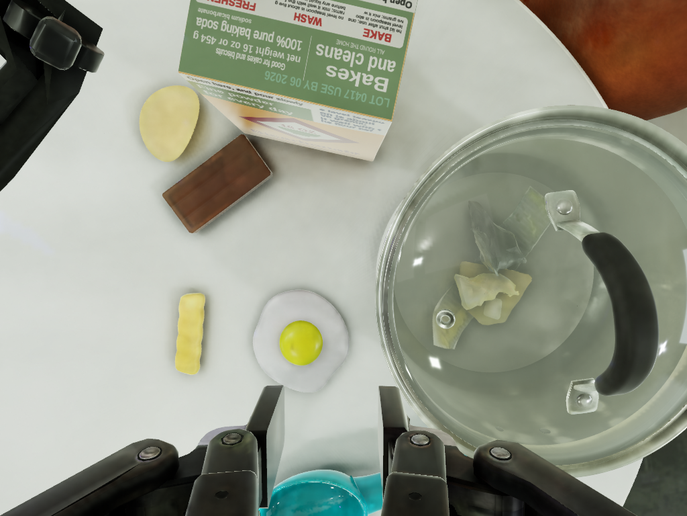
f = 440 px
Given the metal pot at (679, 149) and the toy fried egg at (300, 353), the farther one from the lens is the toy fried egg.
Looking through the camera, the toy crinkled chip at (185, 356) is about 0.298 metres away.
Of the spot at pixel (451, 486) and the brown bar at (215, 197), the lower depth value goes to the spot at pixel (451, 486).
A straight line from the brown bar at (215, 197) to the metal pot at (679, 149) would be 0.255 metres long.
